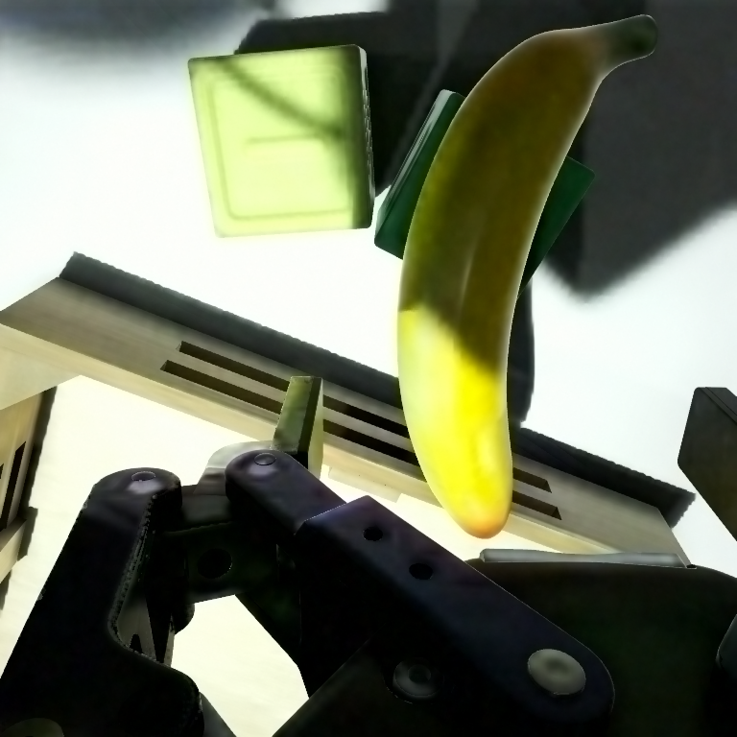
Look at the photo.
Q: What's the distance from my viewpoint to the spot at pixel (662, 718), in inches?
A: Estimated at 2.8 inches.
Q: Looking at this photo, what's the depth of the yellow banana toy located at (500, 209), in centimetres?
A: About 18.2 centimetres from the camera.
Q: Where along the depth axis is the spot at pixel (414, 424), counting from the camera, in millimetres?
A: It's 222 millimetres away.
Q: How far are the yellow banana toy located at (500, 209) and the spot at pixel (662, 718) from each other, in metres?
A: Approximately 0.137 metres.
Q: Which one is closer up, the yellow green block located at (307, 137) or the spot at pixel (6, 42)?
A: the yellow green block located at (307, 137)
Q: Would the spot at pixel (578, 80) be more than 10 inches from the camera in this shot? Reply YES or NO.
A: NO
